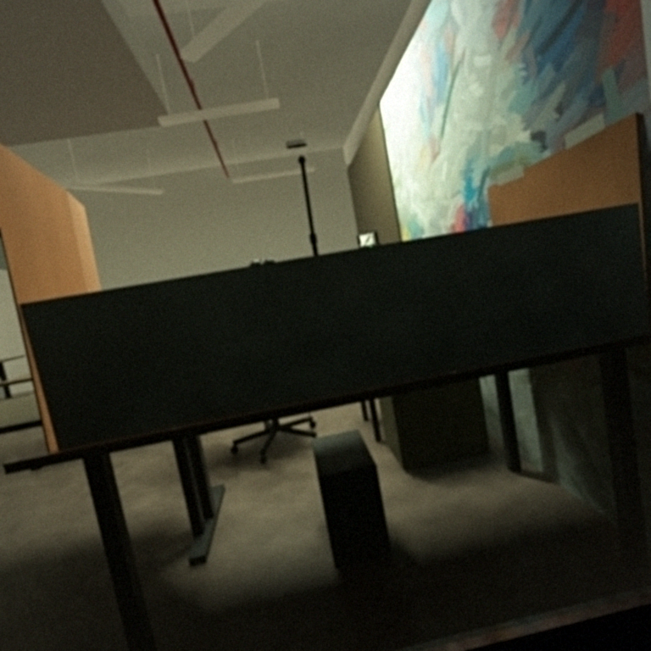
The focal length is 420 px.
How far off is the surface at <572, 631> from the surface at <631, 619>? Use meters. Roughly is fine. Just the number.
0.17
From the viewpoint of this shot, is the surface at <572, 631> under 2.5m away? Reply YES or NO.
YES.
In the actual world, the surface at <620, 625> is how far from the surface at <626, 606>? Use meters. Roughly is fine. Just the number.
0.05
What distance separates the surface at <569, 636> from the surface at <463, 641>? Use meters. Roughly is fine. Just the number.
0.28
